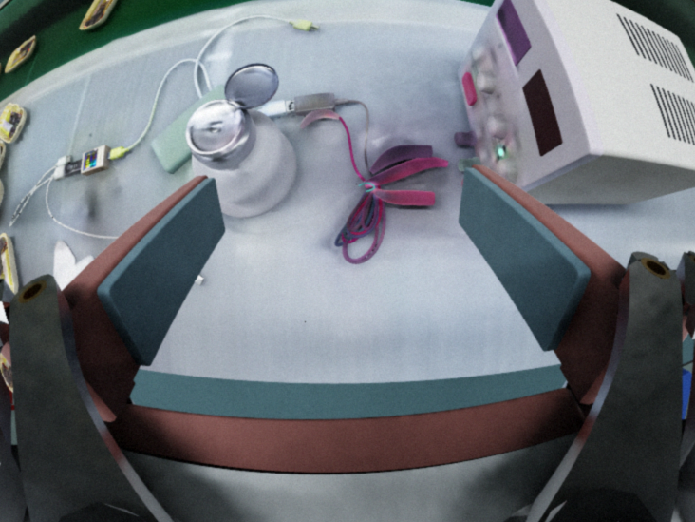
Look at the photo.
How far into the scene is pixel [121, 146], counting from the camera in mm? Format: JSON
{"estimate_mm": 270}
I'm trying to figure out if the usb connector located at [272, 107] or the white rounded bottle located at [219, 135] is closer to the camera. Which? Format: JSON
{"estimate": "white rounded bottle"}
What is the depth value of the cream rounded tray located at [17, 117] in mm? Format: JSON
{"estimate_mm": 268}
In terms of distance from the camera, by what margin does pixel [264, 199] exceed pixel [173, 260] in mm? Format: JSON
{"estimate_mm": 184}
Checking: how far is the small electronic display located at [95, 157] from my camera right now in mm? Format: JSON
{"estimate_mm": 267}
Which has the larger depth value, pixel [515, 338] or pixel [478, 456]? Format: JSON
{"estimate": "pixel [515, 338]"}
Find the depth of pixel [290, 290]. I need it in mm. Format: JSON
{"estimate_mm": 272}
